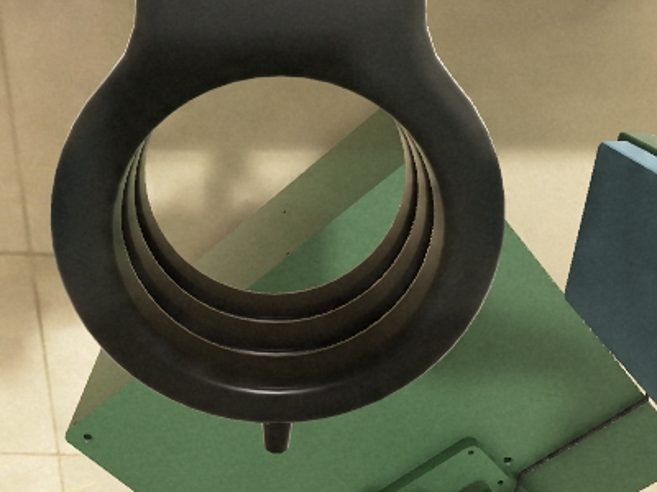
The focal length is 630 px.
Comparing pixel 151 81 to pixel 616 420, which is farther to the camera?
pixel 616 420

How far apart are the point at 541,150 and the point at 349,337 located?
0.813 meters

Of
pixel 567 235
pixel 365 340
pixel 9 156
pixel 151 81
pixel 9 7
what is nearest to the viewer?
pixel 151 81

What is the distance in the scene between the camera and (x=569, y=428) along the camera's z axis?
0.730 m

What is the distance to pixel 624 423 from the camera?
0.733m

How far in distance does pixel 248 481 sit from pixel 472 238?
2.322 feet

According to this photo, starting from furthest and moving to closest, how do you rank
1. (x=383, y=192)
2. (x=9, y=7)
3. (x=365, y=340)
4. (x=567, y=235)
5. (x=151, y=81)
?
(x=567, y=235) → (x=9, y=7) → (x=383, y=192) → (x=365, y=340) → (x=151, y=81)

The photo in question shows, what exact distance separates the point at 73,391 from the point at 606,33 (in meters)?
0.886

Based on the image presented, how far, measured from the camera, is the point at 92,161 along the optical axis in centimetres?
7.3

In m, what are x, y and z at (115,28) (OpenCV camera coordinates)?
(-0.253, -0.259, 0.737)

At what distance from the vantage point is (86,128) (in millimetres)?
72

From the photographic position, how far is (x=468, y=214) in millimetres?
81

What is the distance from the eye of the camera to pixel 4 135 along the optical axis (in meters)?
0.776

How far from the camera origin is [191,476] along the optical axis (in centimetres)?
71.6

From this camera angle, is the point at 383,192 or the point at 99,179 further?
the point at 383,192

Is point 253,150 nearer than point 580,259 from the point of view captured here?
No

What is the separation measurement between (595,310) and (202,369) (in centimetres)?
5.2

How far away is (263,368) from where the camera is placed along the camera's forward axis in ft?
0.307

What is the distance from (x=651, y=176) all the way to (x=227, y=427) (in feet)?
2.194

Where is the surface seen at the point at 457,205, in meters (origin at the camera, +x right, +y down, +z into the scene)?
(0.016, -0.005, 0.081)

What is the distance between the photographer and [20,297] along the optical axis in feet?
2.869

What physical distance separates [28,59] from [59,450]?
618mm

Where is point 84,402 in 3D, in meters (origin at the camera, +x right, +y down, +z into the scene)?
(-0.280, 0.180, 0.706)
